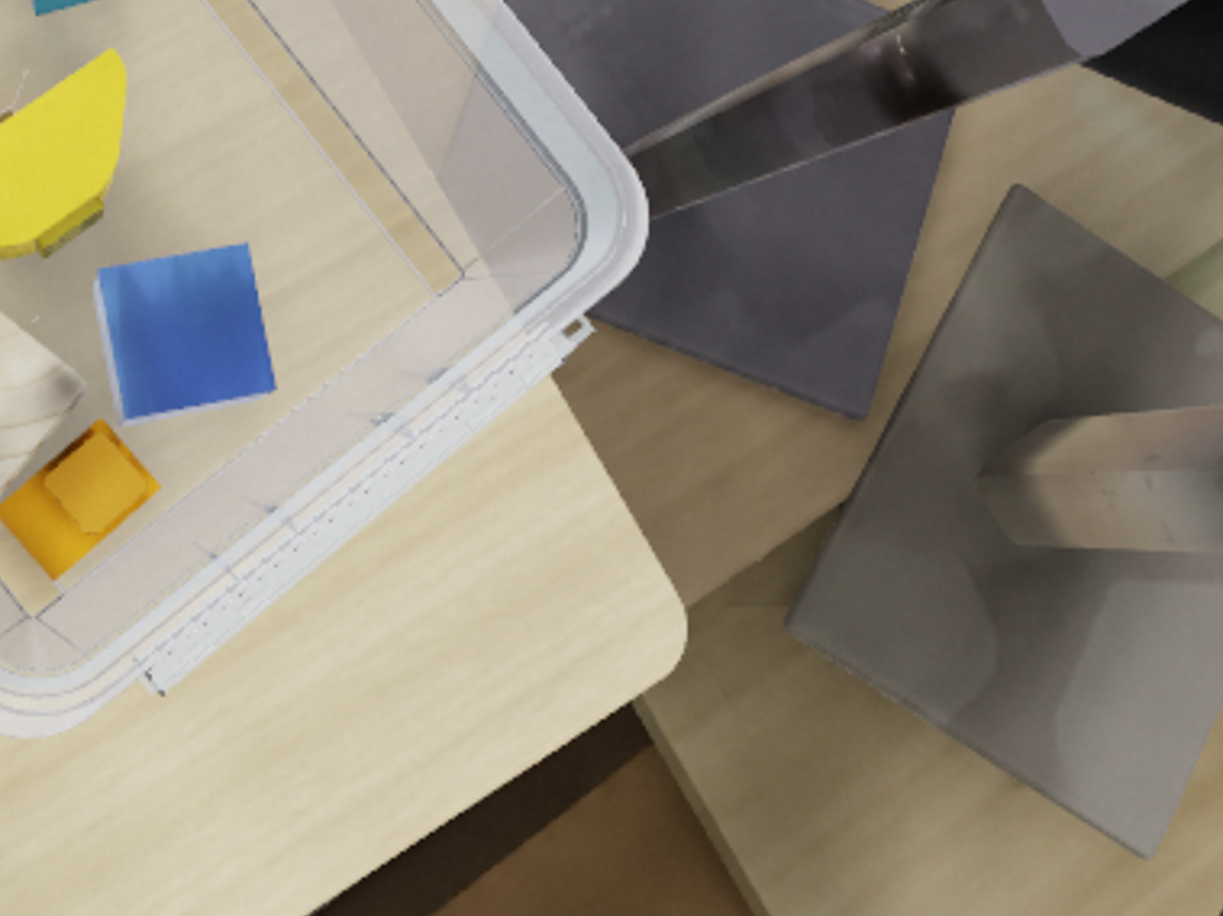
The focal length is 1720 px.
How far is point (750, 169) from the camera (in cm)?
66.6
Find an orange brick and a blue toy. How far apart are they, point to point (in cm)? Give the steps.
Orange brick: pixel (66, 533), depth ≈ 58.2 cm
Blue toy: pixel (159, 353), depth ≈ 56.6 cm
Gap in the image plane ≈ 7.1 cm
Depth gap = 58.2 - 56.6 = 1.6 cm
Straight-line distance = √(gap in the image plane² + depth gap²) = √(7.1² + 1.6²) = 7.3 cm
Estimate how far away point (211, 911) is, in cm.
59.4
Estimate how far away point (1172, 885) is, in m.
0.84
